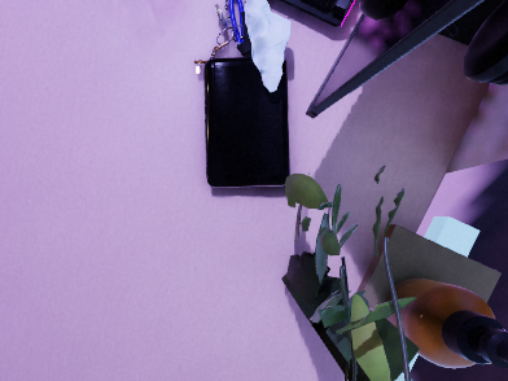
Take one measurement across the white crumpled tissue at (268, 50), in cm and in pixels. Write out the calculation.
Actual size ~ 11.1 cm
Opposite edges: (268, 1), (268, 89)
Size in pixels = 89 - 1 = 88 px
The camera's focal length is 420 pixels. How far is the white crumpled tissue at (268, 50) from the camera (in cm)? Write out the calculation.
Depth = focal length * actual size / size in pixels = 420 * 11.1 / 88 = 53.0 cm
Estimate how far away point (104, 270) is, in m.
0.57
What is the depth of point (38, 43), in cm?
58.8
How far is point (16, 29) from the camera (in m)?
0.59
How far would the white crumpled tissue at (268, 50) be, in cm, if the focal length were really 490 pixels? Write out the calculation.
Depth = focal length * actual size / size in pixels = 490 * 11.1 / 88 = 61.8 cm
